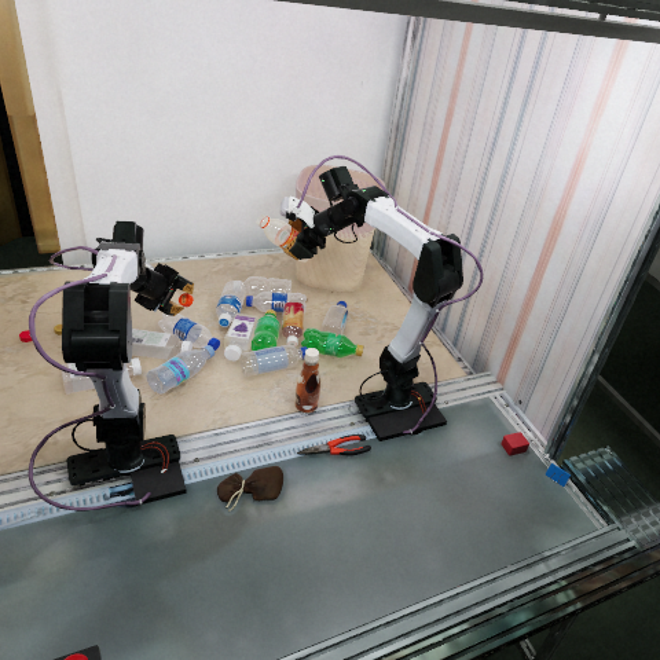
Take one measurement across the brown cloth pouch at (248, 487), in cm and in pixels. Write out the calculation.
Real size ≈ 12.8 cm
Edge pixels: (218, 495), (282, 479)
Size in the image = √((282 - 218)² + (495 - 479)²) = 66 px
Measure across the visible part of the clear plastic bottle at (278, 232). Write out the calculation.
Real size ≈ 9.1 cm
Edge pixels: (258, 217), (291, 241)
Size in the image = √((291 - 258)² + (241 - 217)²) = 41 px
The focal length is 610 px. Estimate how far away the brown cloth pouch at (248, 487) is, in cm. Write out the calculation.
Depth = focal length · real size / size in the image = 610 · 12.8 / 66 = 118.3 cm
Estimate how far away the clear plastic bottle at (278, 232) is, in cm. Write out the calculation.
Depth = focal length · real size / size in the image = 610 · 9.1 / 41 = 135.4 cm
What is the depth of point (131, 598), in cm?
102.6
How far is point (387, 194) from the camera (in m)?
1.335
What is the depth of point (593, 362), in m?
1.294
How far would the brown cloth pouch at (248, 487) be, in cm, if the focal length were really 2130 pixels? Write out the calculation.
Depth = focal length · real size / size in the image = 2130 · 12.8 / 66 = 413.1 cm
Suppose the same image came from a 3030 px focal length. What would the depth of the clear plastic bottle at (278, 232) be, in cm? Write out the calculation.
Depth = focal length · real size / size in the image = 3030 · 9.1 / 41 = 672.5 cm
